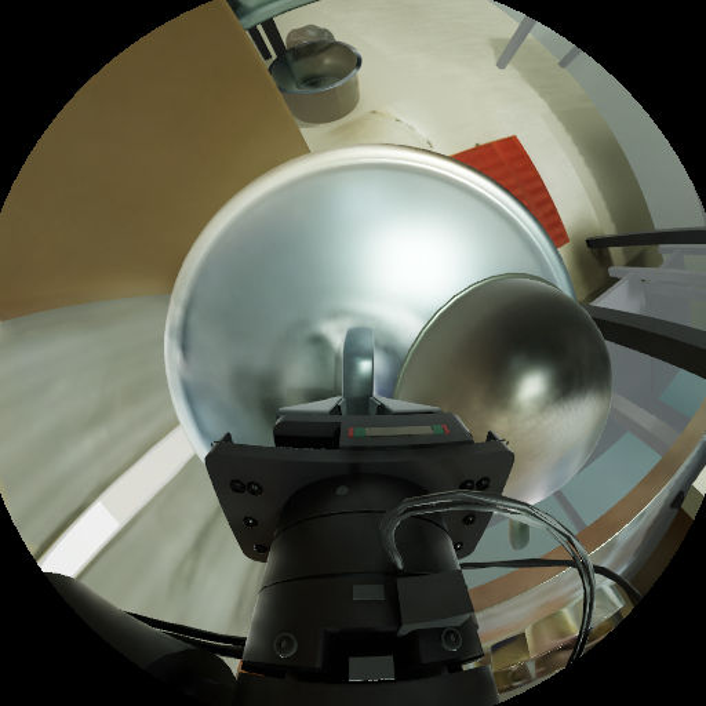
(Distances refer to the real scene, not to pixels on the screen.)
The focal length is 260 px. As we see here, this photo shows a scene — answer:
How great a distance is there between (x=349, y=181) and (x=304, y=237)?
0.175 feet

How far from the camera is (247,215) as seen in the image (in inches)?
6.67

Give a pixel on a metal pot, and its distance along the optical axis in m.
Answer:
(317, 69), 0.580 m

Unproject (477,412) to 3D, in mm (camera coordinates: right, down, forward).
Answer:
(67, 32, 126)

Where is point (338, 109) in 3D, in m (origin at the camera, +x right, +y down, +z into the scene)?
(-0.050, -0.845, 0.629)

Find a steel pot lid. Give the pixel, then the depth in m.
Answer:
[396,218], 0.160 m

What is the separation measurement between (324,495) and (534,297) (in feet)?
0.511

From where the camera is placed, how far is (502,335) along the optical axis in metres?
0.127

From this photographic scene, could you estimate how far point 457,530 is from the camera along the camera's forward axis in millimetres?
79

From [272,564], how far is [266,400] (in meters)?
0.156

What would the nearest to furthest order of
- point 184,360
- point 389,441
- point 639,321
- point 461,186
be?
point 389,441 → point 461,186 → point 184,360 → point 639,321

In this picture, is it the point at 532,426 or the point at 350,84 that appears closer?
the point at 532,426

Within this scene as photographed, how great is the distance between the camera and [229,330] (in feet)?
0.609

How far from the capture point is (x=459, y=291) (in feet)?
0.549

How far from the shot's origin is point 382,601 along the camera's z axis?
0.104 feet

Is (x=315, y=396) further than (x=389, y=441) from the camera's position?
Yes

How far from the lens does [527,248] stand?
0.161m

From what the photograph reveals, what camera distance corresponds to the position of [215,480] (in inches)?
2.85

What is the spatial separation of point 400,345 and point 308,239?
9.7 cm
